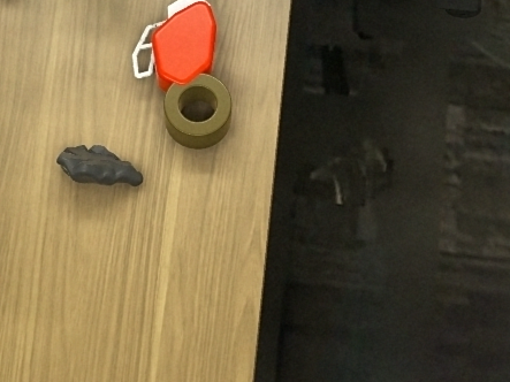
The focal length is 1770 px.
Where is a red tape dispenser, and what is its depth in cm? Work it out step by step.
Position in the image: (179, 69)
Edge pixels: (168, 14), (195, 149)
Size in pixels = √((195 − 168)² + (149 − 14)²) = 138 px
Physical size ≈ 16.5 cm
Depth = focal length × physical size ÷ size in pixels = 1770 × 16.5 ÷ 138 = 211.6 cm
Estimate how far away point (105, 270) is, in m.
2.034
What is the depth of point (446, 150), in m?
2.813
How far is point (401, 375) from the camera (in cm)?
266.5
